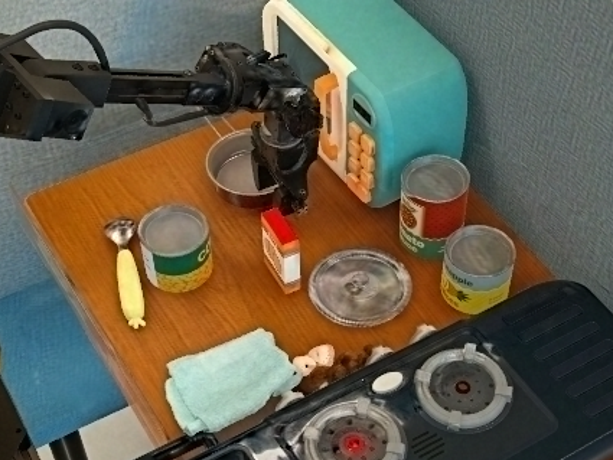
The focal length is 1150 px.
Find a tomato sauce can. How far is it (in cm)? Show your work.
Position in the image: (427, 182)
Endpoints: (432, 259), (436, 154)
Span in pixels = √((436 − 432)² + (259 − 154)²) = 105 px
True span ≈ 10.3 cm
Distance = focal length × true span ÷ span in pixels = 1150 × 10.3 ÷ 105 = 112.8 cm
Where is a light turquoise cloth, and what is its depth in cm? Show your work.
Position in the image: (204, 382)
Endpoints: (170, 406), (288, 355)
Span in pixels = √((288 − 170)² + (406 − 355)²) = 129 px
True span ≈ 11.5 cm
Distance = focal length × true span ÷ span in pixels = 1150 × 11.5 ÷ 129 = 102.5 cm
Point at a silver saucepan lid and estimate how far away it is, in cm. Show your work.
Position in the image: (382, 289)
Endpoints: (309, 286), (412, 286)
Span in pixels = 412 − 309 = 103 px
True span ≈ 10.1 cm
Distance = focal length × true span ÷ span in pixels = 1150 × 10.1 ÷ 103 = 112.8 cm
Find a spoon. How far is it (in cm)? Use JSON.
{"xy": [130, 307], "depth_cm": 108.9}
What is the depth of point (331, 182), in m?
1.21
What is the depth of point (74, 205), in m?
1.19
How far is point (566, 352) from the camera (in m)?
1.03
